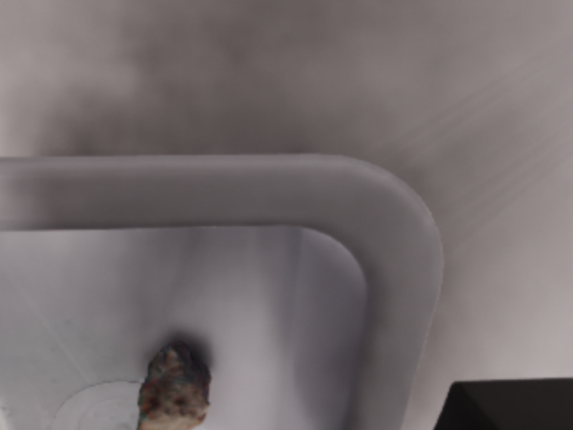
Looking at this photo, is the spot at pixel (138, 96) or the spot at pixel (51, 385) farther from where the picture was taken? spot at pixel (51, 385)
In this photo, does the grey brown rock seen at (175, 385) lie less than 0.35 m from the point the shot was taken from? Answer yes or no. Yes
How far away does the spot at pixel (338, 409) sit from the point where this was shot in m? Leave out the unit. 0.14
